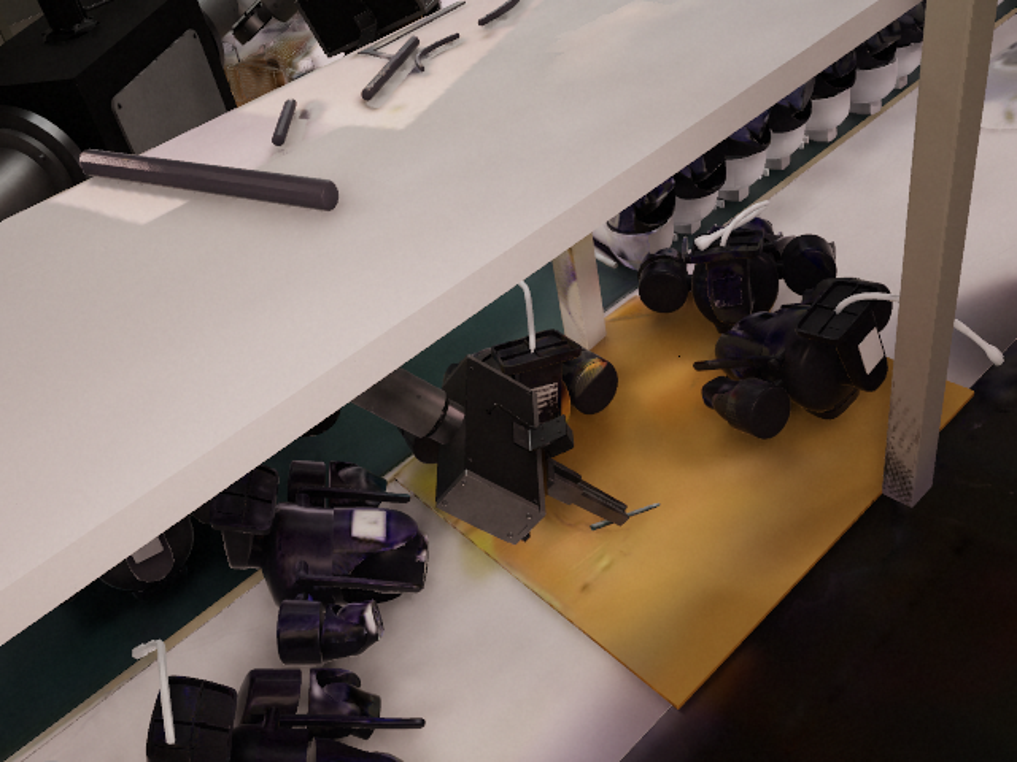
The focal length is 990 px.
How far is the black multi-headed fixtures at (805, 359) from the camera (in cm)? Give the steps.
True size ≈ 22.2 cm
Edges: (706, 406), (889, 320)
Size in pixels = √((889 − 706)² + (406 − 320)²) = 202 px
Depth = focal length × true size / size in pixels = 990 × 22.2 / 202 = 108.8 cm
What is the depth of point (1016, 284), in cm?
117.9
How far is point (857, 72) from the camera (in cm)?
149.4
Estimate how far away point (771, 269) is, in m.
1.13
